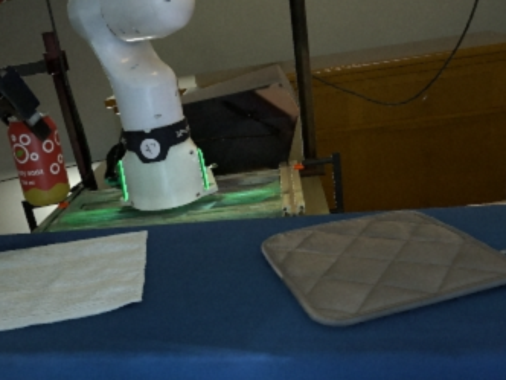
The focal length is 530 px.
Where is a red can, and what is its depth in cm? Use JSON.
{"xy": [34, 177], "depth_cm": 70.7}
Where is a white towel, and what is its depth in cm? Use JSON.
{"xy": [107, 275], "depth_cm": 61.8}
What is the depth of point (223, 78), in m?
2.468
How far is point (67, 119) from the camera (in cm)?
114.3
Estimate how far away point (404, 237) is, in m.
0.588
